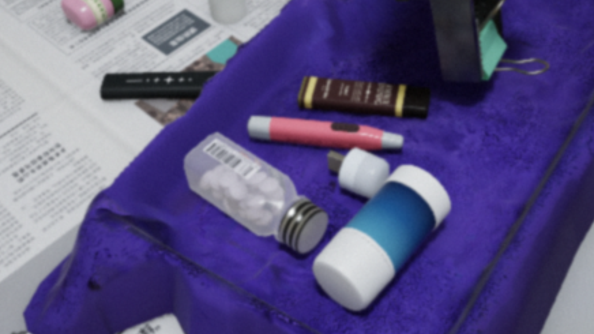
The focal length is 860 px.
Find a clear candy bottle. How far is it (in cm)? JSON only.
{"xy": [259, 194], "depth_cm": 46.5}
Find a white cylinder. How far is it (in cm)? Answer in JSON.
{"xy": [229, 7], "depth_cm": 61.9}
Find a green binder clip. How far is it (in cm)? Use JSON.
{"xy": [489, 34], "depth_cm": 53.3}
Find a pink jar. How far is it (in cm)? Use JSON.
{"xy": [85, 12], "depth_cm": 62.6}
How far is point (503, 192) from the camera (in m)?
0.487
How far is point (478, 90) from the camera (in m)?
0.546
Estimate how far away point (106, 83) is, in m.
0.581
